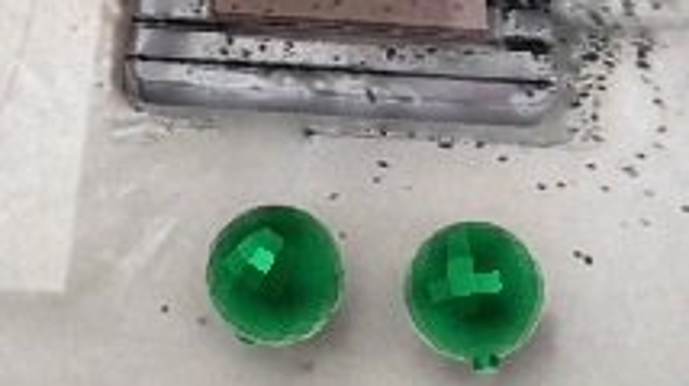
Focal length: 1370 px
> For this image, determine the depth of the green ball at pixel x=255, y=258. Measure in inches. Return JSON.
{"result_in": 18.8}
> camera to point x=413, y=20 distance pls
Measure in inches. Return JSON.
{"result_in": 22.0}
> Estimate how far point x=278, y=78 lies from the green ball at pixel x=255, y=258 in the physical scene. Measure in inches. Return JSON.
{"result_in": 4.1}
> Give me the depth of point x=391, y=114. Measure in inches. Return JSON.
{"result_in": 22.3}
> Using depth, how far is point x=413, y=20 from point x=294, y=98? Measure in inches. Return JSON.
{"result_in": 2.3}
> depth of point x=278, y=78
Measure in inches. Return JSON.
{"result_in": 21.8}
